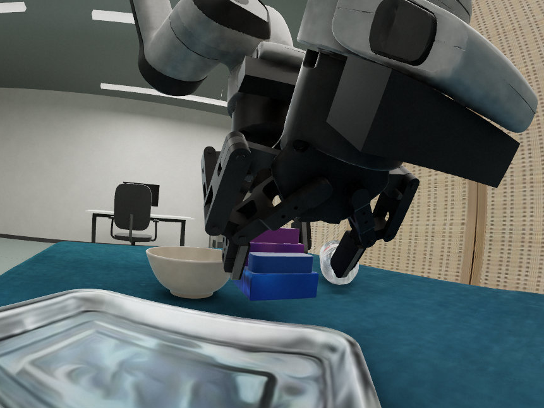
1. between the spot at pixel (225, 332) and the spot at pixel (184, 31) which is further from camera
spot at pixel (184, 31)
2. between the spot at pixel (193, 316) and the spot at pixel (247, 127) which is further from camera
spot at pixel (247, 127)
3. between the spot at pixel (314, 353) and the cream bowl at pixel (182, 280) which is further from camera
cream bowl at pixel (182, 280)
4. between the spot at pixel (223, 0) and the spot at pixel (369, 66) which is further from camera
spot at pixel (223, 0)
5. Find the distance between the spot at pixel (369, 66) and the cream bowl at pixel (182, 280). Use centimetres. Digits only.
28.1
6. What's the length of the vector from the spot at pixel (247, 127) to the spot at pixel (193, 316)? Use centimetres. Digits only.
18.4
